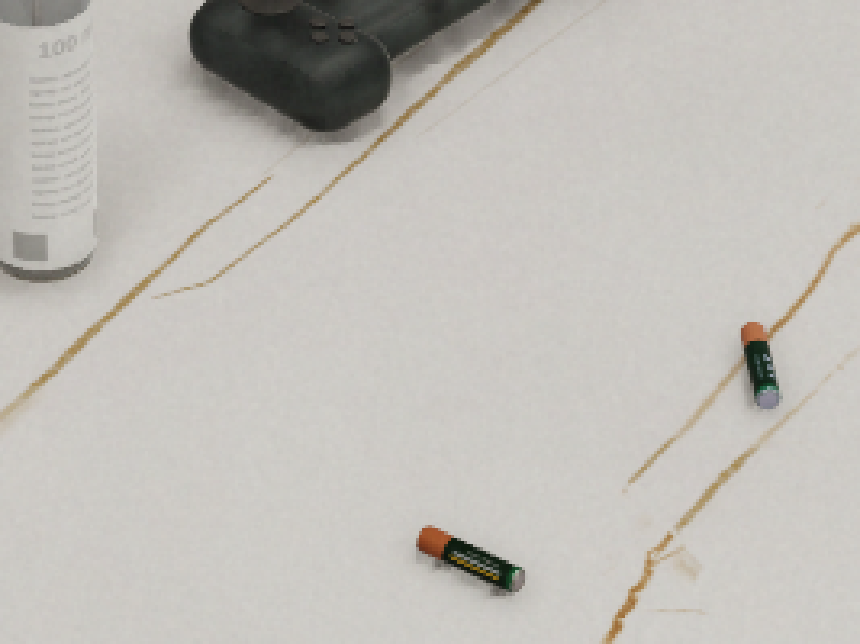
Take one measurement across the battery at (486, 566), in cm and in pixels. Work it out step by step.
Real size ≈ 4.5 cm
Edges: (419, 535), (524, 584)
Size in pixels = √((524 - 419)² + (584 - 535)²) = 116 px
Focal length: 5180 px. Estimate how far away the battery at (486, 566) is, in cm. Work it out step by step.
Depth = focal length · real size / size in pixels = 5180 · 4.5 / 116 = 200.9 cm
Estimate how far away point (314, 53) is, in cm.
214.0
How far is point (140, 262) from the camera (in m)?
2.080
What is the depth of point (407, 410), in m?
2.006
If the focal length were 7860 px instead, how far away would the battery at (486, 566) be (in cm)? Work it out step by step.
Depth = focal length · real size / size in pixels = 7860 · 4.5 / 116 = 304.9 cm
